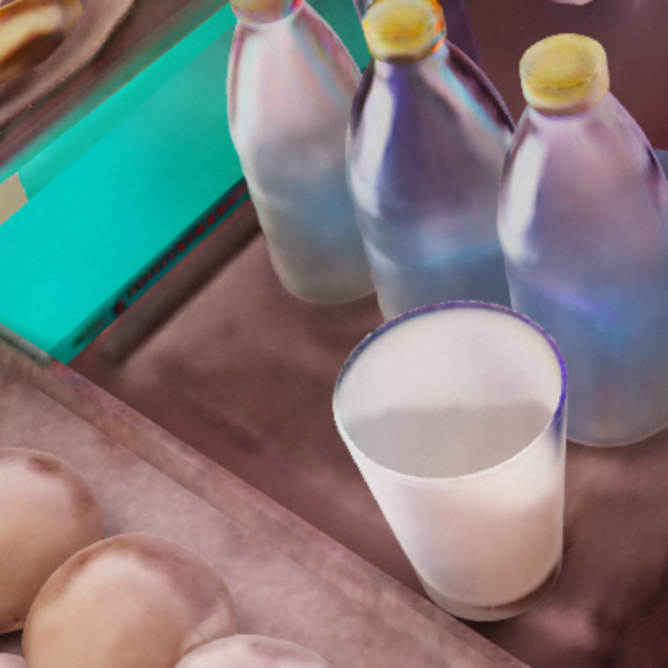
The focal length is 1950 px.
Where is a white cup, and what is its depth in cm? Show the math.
Location: (456, 374)
Edges: (352, 456), (564, 463)
Size in the image = √((564 - 352)² + (463 - 456)²) = 212 px
True size ≈ 7.4 cm
Distance = focal length · true size / size in the image = 1950 · 7.4 / 212 = 68.1 cm
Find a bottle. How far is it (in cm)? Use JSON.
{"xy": [578, 274], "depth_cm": 68.5}
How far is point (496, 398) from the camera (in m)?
0.71
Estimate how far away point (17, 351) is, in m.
0.84
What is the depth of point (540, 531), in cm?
68.4
